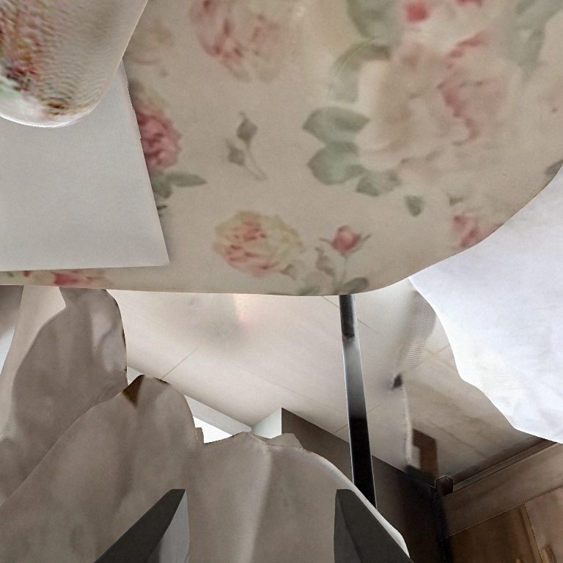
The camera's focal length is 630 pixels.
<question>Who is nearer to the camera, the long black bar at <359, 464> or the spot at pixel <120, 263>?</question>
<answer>the spot at pixel <120, 263></answer>
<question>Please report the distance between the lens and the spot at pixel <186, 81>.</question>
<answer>approx. 343mm</answer>
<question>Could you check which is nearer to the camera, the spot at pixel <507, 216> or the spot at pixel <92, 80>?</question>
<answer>the spot at pixel <92, 80></answer>
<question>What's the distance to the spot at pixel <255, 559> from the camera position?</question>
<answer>approx. 373mm</answer>
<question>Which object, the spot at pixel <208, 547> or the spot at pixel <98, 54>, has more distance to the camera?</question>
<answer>the spot at pixel <208, 547></answer>
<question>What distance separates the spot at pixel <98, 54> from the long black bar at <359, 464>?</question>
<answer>approx. 401mm</answer>
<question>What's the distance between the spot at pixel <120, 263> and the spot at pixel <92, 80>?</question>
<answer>approx. 173mm</answer>
